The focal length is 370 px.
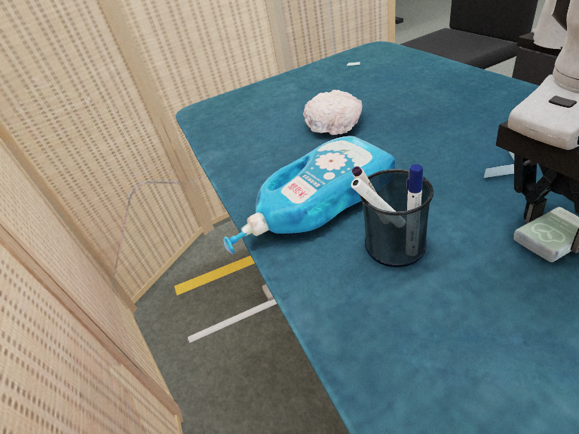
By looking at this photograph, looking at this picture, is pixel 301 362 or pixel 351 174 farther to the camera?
pixel 301 362

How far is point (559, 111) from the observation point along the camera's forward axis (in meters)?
0.33

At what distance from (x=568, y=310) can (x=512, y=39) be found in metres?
1.57

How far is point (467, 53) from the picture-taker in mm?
1537

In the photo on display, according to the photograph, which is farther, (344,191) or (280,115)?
(280,115)

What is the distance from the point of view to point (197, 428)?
108.4cm

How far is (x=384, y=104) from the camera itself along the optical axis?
848 mm

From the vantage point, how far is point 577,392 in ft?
1.13

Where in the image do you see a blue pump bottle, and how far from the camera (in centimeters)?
(295,194), 55.0 centimeters

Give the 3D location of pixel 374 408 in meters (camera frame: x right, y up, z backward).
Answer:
(0.084, -0.190, -0.365)

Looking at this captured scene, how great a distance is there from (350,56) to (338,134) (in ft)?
1.55

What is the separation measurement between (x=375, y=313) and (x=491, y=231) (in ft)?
0.68

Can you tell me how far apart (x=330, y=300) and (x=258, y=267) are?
0.398 feet

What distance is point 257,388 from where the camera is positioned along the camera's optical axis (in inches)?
44.94

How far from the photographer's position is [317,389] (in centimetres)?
110.5

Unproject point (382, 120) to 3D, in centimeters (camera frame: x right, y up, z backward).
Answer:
(20.0, 20.8, -79.5)

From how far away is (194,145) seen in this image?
2.828ft

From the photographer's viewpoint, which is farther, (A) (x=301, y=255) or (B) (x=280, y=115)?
(B) (x=280, y=115)
